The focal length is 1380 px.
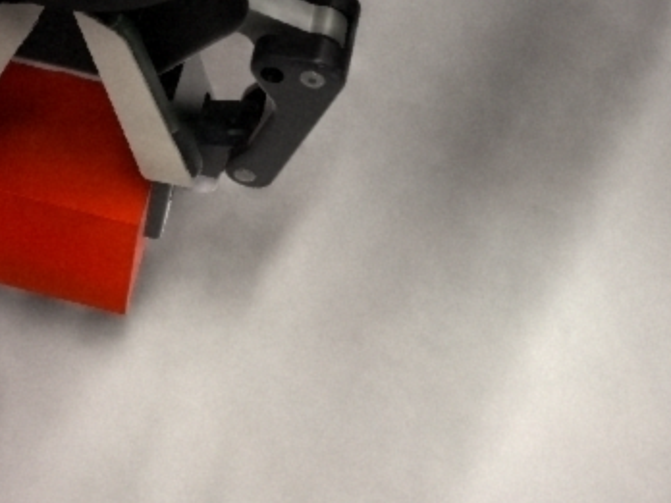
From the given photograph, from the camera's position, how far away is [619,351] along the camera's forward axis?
19.49 inches

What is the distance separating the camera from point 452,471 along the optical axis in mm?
458

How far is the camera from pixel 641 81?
562 millimetres

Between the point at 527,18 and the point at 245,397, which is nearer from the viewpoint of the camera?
the point at 245,397

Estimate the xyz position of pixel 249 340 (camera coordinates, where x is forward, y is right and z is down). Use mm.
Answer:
(468, -29, 30)

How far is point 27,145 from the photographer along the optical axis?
38.5cm

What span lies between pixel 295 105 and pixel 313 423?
0.15 metres

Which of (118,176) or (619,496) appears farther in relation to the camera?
(619,496)

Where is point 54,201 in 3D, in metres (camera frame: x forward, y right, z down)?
(0.378, -0.077, -0.014)

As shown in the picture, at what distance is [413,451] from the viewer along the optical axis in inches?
18.08

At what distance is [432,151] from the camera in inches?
20.63

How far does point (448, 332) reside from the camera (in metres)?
0.48

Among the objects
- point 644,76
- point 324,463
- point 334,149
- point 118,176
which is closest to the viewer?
point 118,176

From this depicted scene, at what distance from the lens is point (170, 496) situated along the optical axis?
43.5 centimetres

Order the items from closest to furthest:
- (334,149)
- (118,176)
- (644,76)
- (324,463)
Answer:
(118,176) → (324,463) → (334,149) → (644,76)

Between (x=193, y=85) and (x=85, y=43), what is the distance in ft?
0.12

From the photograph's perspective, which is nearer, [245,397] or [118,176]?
[118,176]

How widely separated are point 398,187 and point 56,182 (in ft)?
0.54

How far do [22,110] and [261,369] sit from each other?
0.13 meters

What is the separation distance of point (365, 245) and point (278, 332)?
0.05 metres

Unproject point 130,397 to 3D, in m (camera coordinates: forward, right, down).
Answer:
(0.449, -0.067, 0.048)

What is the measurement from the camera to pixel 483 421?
47.0 centimetres

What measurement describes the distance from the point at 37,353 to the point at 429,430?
0.435 ft
